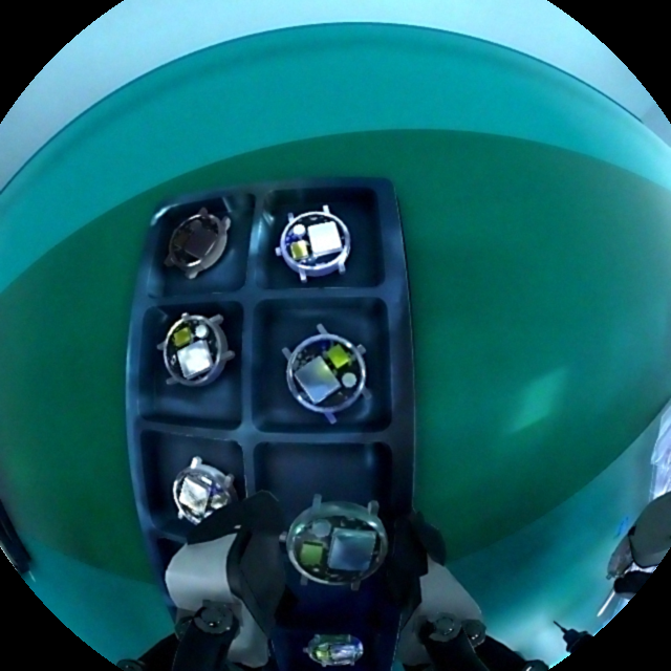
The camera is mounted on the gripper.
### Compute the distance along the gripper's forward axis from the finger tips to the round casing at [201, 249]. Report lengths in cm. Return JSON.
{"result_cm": 7.2}

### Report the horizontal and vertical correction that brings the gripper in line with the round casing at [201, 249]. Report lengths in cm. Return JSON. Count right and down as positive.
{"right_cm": -7.5, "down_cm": -10.9}

